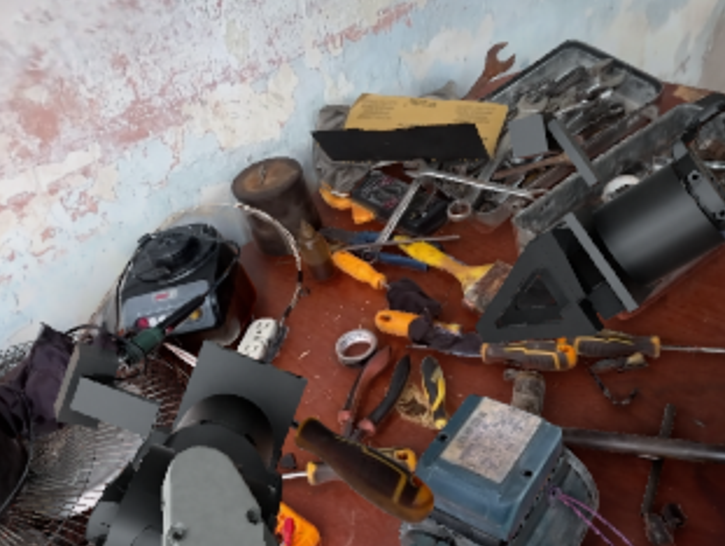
Compute the depth of the hammer at 674,449 in camera coordinates. (in centimetres)
Answer:
The depth is 64.9 cm.
Estimate the distance between the camera and the yellow grey screwdriver at 614,348. (in centimetres)
Answer:
That's 74.6 cm.
Which of these is closer to the viewer: the sandpaper sheet at 402,141 or the electric motor at 479,446?
Answer:
The electric motor, by the look of it.
Please compare the spot at pixel 476,141 and the spot at pixel 120,418 and say which is nearer to the camera.
Answer:
The spot at pixel 120,418 is nearer the lens.
The spot at pixel 495,313 is how far from the camera (centimetres)?
Answer:
It's roughly 50.3 cm from the lens.
Say whether the spot at pixel 311,365 sits closer to the lens than the spot at pixel 430,507 does. (Y/N)
Answer:
N
Give me the range from the camera to the spot at pixel 579,453. (in centimetres)
Answer:
68.9 cm from the camera.
